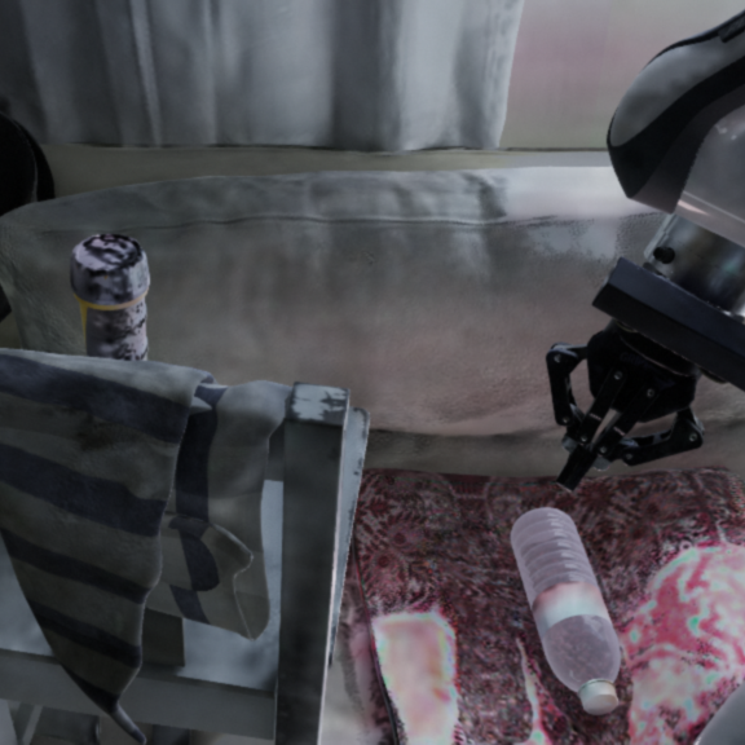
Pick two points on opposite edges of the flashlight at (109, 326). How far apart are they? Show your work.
True size: about 4.2 cm
Edge pixels: (82, 329), (144, 324)
Apparent size = sqrt((144 - 82)^2 + (329 - 324)^2) = 62 px
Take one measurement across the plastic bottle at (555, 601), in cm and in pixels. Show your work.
True size: about 6.1 cm
Edge pixels: (531, 609), (598, 588)
Apparent size = sqrt((598 - 531)^2 + (609 - 588)^2) = 70 px
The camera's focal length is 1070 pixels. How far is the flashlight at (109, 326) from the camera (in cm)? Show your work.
Distance from the camera = focal length * true size / apparent size = 1070 * 4.2 / 62 = 72.5 cm
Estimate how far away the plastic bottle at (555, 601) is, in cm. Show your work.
Distance from the camera = focal length * true size / apparent size = 1070 * 6.1 / 70 = 93.2 cm
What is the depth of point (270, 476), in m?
0.558
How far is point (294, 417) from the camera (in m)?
0.525
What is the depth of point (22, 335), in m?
1.085
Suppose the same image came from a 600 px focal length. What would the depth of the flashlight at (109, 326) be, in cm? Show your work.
Distance from the camera = focal length * true size / apparent size = 600 * 4.2 / 62 = 40.6 cm
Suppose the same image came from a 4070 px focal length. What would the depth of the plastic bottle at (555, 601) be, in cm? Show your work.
Distance from the camera = focal length * true size / apparent size = 4070 * 6.1 / 70 = 354.7 cm
